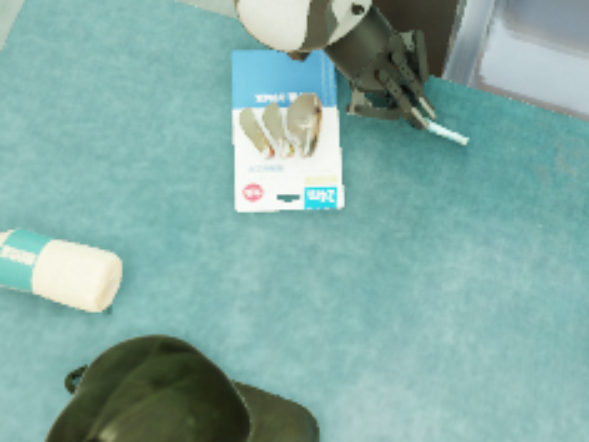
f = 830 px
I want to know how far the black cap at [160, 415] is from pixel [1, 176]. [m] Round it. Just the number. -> 0.37
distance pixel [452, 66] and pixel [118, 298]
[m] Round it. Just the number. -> 0.73
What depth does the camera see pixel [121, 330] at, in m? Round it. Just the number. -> 0.96
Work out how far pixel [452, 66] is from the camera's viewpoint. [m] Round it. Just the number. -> 1.40
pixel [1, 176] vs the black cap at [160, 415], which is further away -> pixel [1, 176]
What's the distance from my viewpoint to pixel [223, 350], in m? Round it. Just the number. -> 0.95
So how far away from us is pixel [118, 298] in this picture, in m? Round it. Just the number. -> 0.97
